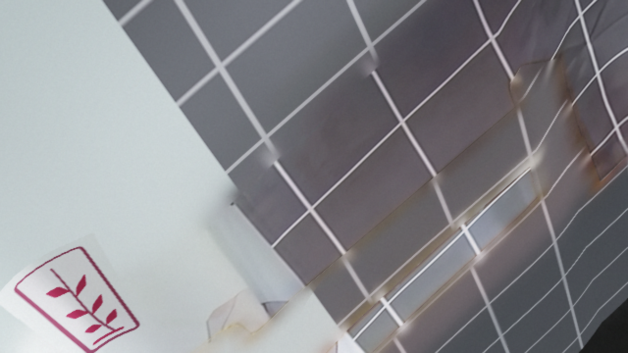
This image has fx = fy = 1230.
Prompt: Quick check: how far is point (594, 336) from point (607, 321) in m? Format: JSON
Response: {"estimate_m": 0.04}

Prompt: Next, the distance between point (624, 328) and point (601, 332). Answer in m. Format: JSON
Response: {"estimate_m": 0.04}

Prompt: What's the depth to point (608, 323) in m? Format: JSON
Response: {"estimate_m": 2.26}

Prompt: For this image, is point (627, 302) less than 1.8 m away from the camera? Format: JSON
Response: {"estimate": false}

